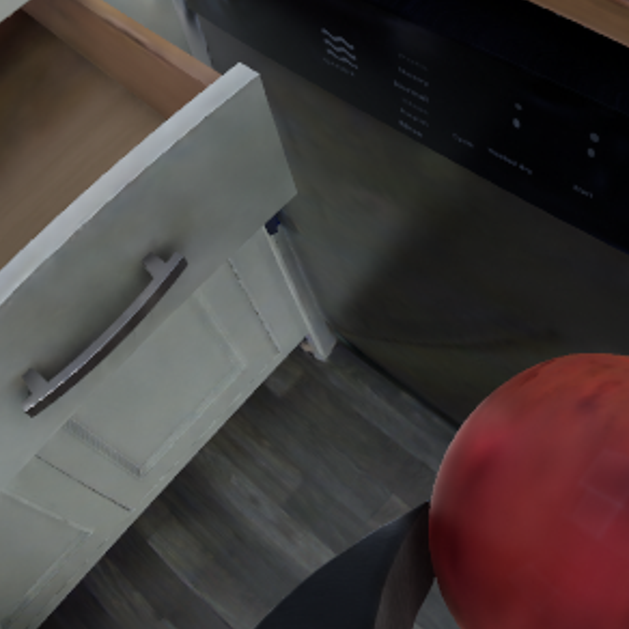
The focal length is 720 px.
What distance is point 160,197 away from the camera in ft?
1.360

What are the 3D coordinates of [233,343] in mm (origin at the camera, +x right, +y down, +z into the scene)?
(-116, 42, 1027)

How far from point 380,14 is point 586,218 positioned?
16.9 centimetres

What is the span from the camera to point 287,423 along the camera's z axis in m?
1.191

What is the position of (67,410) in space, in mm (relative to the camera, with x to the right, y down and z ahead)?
(-165, 65, 458)

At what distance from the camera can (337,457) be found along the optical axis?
1.146 metres

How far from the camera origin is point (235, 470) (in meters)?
1.170

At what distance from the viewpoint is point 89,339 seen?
17.22 inches

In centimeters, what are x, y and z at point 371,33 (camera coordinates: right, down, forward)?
(3.0, -16.6, 40.2)

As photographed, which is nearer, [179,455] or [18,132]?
[18,132]

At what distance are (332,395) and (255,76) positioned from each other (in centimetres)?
83.5

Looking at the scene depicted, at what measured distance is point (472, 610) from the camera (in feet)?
0.387

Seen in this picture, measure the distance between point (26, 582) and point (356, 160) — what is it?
805mm

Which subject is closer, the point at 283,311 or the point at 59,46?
the point at 59,46

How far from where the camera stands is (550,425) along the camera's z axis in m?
0.115

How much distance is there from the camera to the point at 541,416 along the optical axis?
118 mm

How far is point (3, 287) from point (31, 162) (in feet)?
0.770

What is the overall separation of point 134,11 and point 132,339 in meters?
0.306

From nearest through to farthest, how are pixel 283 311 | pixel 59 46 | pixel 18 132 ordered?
pixel 18 132
pixel 59 46
pixel 283 311

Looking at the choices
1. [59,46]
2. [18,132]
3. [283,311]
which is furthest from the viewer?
[283,311]

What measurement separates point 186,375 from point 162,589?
37.9cm

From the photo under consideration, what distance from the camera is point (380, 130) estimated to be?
0.493 meters
